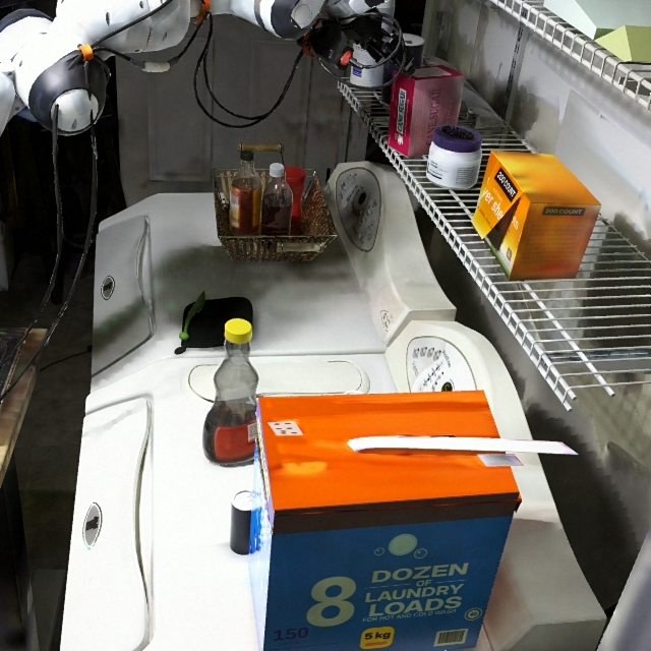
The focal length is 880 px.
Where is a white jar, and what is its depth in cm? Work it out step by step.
Position in the image: (461, 177)
Endpoints: (427, 163), (479, 171)
Size in the image = √((479 - 427)² + (171 - 163)²) = 53 px
Physical size ≈ 9.3 cm
Distance = focal length · physical size / size in the image = 880 · 9.3 / 53 = 154.4 cm
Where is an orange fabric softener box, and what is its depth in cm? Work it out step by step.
Position in the image: (525, 239)
Endpoints: (477, 203), (591, 234)
Size in the image = √((591 - 477)² + (234 - 203)²) = 118 px
Physical size ≈ 18.3 cm
Distance = focal length · physical size / size in the image = 880 · 18.3 / 118 = 136.5 cm
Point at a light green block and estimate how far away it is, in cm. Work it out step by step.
Position in the image: (631, 47)
Endpoints: (623, 26), (623, 60)
Size in the image = 60 - 26 = 34 px
Physical size ≈ 3.7 cm
Distance = focal length · physical size / size in the image = 880 · 3.7 / 34 = 95.8 cm
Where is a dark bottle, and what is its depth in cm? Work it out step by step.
Position in the image: (278, 223)
Endpoints: (261, 202), (292, 204)
Size in the image = √((292 - 261)² + (204 - 202)²) = 31 px
Physical size ≈ 6.8 cm
Distance = focal length · physical size / size in the image = 880 · 6.8 / 31 = 193.0 cm
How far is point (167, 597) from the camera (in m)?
1.175
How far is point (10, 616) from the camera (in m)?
1.738
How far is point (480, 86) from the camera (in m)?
2.075
